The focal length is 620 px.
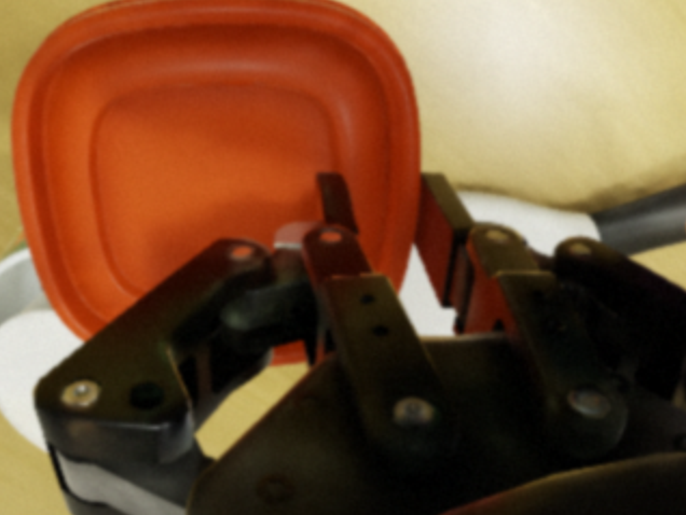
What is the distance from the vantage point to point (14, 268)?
0.294m

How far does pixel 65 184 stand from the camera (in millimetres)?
159

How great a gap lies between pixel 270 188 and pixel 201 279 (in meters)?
0.063

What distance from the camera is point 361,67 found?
0.155m

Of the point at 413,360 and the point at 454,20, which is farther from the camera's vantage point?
the point at 454,20

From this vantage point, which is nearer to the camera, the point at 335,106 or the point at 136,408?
the point at 136,408

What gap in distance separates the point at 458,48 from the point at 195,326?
247 millimetres

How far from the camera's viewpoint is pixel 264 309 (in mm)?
123

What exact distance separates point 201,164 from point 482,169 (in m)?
0.211

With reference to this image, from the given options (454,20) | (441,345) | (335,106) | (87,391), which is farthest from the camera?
(454,20)

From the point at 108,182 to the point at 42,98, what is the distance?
0.030 m

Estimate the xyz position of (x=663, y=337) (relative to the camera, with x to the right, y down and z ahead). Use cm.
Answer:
(6.4, 1.6, 11.2)

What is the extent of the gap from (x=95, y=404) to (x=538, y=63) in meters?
0.296

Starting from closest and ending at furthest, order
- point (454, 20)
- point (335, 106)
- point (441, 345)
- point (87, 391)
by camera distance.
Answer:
1. point (87, 391)
2. point (441, 345)
3. point (335, 106)
4. point (454, 20)

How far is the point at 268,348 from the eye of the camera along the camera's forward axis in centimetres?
12.8

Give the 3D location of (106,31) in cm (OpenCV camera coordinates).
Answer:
(-5.6, -5.5, 13.5)

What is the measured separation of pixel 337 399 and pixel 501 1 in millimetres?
265

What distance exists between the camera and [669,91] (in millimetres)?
326

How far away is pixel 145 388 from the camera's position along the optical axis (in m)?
0.086

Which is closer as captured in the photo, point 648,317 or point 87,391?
point 87,391

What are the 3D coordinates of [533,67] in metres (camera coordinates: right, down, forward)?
(0.103, -0.100, 0.311)

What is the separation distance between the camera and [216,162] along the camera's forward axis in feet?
0.536

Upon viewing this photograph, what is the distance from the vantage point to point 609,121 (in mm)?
331
